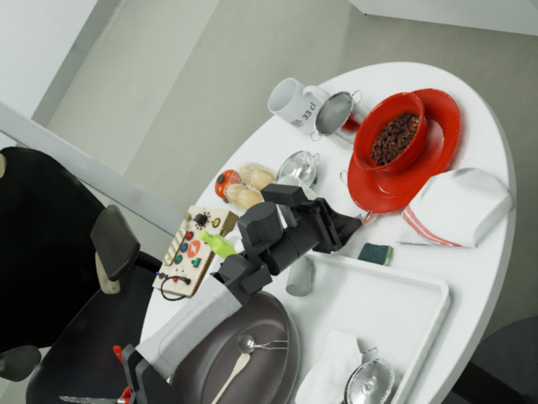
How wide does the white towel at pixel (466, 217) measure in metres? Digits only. 0.16
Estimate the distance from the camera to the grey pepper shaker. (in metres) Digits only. 2.17
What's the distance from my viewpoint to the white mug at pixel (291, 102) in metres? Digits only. 2.36
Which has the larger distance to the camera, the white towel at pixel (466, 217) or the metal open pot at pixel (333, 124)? metal open pot
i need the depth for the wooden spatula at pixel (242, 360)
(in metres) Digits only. 2.21
